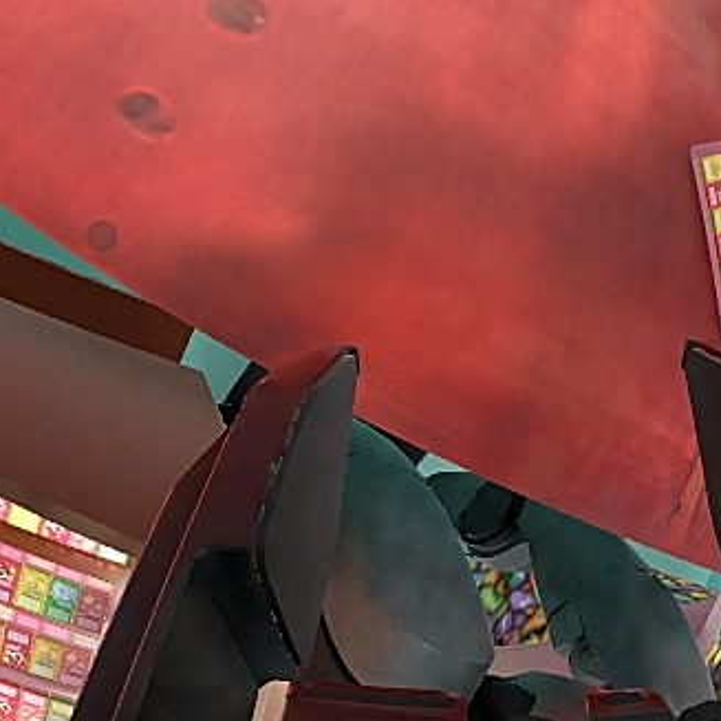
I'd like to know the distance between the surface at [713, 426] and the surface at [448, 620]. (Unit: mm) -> That's roughly 250mm.
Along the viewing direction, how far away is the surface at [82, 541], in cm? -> It's roughly 32.7cm from the lens.
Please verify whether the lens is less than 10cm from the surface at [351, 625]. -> no
